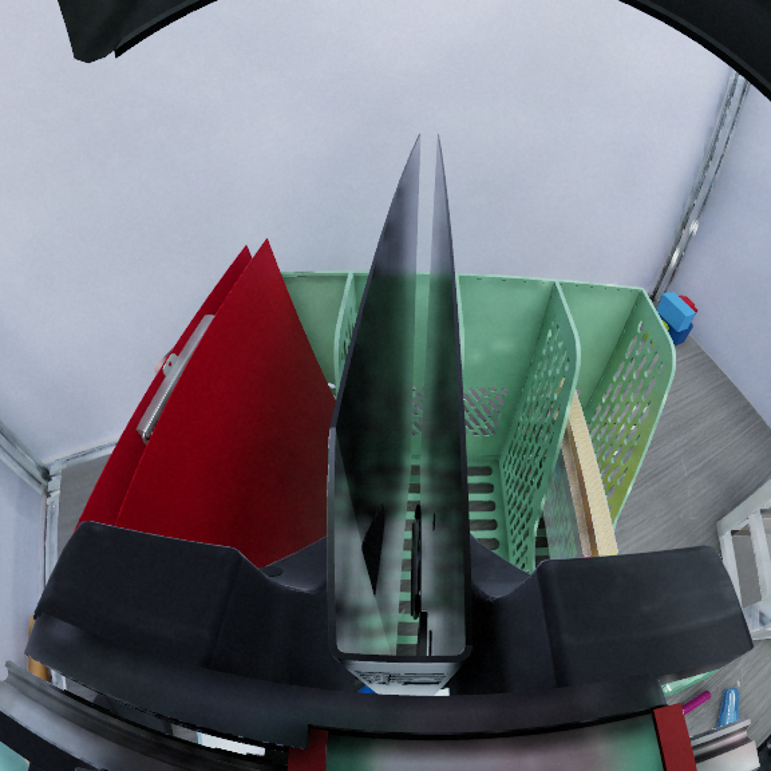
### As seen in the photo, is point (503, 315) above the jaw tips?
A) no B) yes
B) yes

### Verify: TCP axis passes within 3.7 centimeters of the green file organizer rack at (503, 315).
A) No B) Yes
A) No

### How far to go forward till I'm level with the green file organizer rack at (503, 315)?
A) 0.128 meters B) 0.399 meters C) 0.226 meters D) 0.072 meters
C) 0.226 meters

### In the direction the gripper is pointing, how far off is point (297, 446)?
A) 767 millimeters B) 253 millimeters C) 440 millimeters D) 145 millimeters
D) 145 millimeters

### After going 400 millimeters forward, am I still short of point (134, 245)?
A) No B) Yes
A) No

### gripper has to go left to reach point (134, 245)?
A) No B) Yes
B) Yes

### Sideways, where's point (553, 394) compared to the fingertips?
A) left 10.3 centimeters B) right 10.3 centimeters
B) right 10.3 centimeters

